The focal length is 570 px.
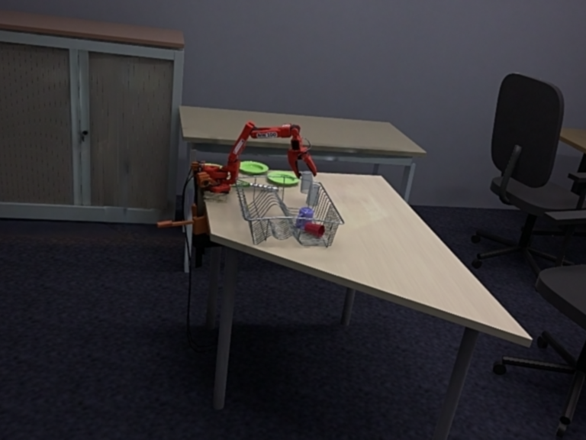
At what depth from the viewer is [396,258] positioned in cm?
175.2

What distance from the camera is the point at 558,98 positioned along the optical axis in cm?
272.7

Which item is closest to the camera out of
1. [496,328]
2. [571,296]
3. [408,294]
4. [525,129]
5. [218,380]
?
[496,328]

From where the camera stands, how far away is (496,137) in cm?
320.3

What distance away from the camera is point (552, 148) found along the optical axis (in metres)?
2.82

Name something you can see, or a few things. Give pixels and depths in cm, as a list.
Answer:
- metal dish rack [294, 227]: 184.5 cm

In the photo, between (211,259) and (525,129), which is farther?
(525,129)

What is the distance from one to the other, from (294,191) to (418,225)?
1.570ft

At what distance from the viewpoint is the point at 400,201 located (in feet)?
7.25

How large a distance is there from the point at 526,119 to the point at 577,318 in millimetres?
1267

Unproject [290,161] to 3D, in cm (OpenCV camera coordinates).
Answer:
(-0.9, -19.4, 191.1)

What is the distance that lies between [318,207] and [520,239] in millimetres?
1834

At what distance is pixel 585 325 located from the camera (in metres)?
2.04

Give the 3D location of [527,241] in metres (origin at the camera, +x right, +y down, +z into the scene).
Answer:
(1.390, 0.129, 3.351)

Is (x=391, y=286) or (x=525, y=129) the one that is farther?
(x=525, y=129)

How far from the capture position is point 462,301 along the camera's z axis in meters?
1.56

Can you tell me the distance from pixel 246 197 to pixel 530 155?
5.604 feet

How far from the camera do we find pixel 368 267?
1.68 meters
